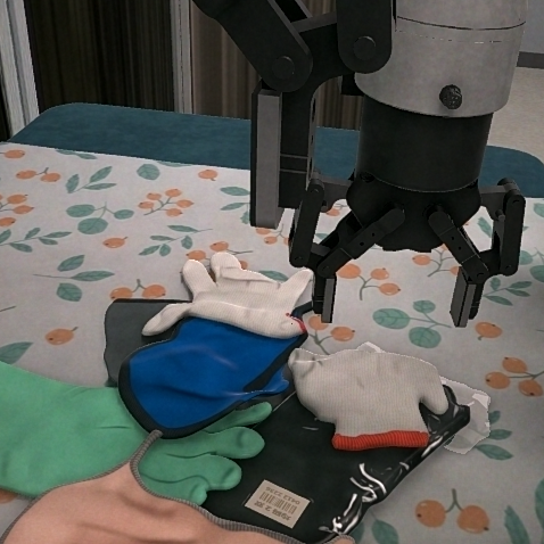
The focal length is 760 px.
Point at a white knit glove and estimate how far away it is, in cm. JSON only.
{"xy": [354, 390], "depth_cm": 57.7}
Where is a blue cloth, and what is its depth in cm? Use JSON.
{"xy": [222, 359], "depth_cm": 62.1}
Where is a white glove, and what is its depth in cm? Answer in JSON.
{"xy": [223, 298], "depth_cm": 69.5}
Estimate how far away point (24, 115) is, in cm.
131.8
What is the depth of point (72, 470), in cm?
51.1
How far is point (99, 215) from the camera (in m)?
0.827
